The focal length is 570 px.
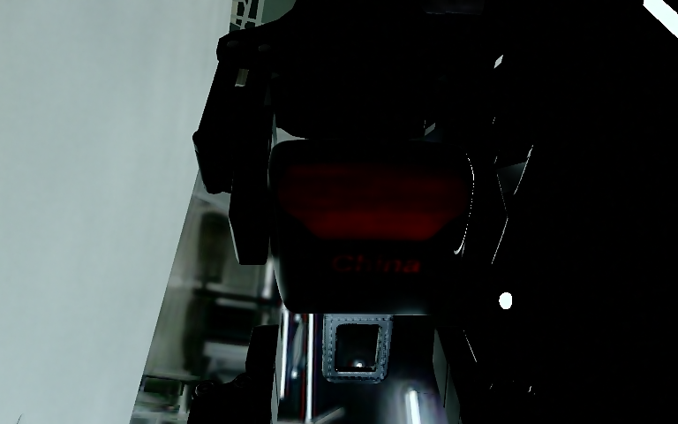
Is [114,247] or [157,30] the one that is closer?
[114,247]

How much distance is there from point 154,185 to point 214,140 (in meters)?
0.80

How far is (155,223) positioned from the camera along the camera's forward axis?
98.4 centimetres

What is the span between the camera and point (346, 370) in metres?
0.19

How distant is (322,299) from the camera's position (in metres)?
0.15

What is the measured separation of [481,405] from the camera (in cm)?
14.7

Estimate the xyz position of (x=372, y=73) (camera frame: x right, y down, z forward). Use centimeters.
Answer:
(1.0, -4.1, 17.1)

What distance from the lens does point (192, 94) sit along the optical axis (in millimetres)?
1200

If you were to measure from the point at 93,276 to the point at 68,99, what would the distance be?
9.24 inches

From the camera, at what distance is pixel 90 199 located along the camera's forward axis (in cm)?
54.4

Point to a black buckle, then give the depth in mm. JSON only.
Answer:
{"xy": [327, 215], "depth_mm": 132}

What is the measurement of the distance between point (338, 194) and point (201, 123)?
0.05 meters

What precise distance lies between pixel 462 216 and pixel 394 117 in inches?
2.28

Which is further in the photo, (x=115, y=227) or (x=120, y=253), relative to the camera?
(x=120, y=253)

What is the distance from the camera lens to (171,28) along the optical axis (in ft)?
2.73

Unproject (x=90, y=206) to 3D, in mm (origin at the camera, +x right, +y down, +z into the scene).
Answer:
(-240, -6, 549)

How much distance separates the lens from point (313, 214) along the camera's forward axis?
132mm

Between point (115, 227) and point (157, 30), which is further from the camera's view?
point (157, 30)
